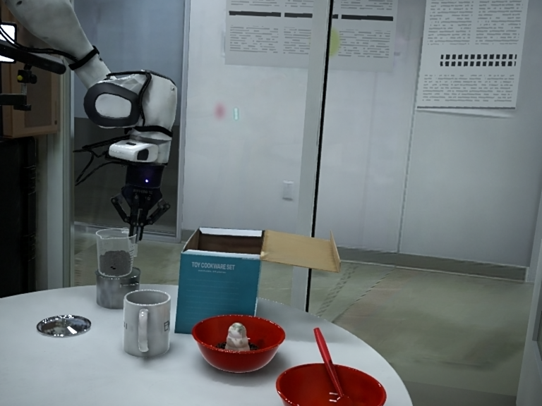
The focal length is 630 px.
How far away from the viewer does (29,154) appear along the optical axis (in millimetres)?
2499

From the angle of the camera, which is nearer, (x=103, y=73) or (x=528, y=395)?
(x=103, y=73)

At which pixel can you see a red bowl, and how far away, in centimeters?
(272, 336), 112.4 centimeters

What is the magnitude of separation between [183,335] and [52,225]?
69.31 inches

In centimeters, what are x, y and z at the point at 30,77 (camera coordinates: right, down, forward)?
(-57.9, -30.2, 151.4)

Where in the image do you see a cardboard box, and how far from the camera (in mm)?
[209,284], 1181 mm

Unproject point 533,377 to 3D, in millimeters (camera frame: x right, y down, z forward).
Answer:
(887, 590, 2121)

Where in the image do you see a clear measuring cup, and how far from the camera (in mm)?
[119, 254], 1284 mm

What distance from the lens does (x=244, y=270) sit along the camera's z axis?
117.4cm

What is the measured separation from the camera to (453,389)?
2.598m

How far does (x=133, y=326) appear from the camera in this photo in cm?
108.2

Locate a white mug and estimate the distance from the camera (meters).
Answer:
(155, 335), 1.089 meters

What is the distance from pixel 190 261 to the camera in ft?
3.851

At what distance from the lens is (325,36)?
240.0cm

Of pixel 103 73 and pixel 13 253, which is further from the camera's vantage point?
pixel 13 253

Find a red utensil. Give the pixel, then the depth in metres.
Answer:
[322, 347], 0.995 metres

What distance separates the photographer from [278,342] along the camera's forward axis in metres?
1.050

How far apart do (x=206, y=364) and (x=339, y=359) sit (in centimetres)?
24.1

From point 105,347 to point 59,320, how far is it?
0.154m

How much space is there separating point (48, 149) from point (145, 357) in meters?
1.831

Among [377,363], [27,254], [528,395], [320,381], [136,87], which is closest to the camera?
[320,381]

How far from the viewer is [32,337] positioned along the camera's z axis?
1.140 m
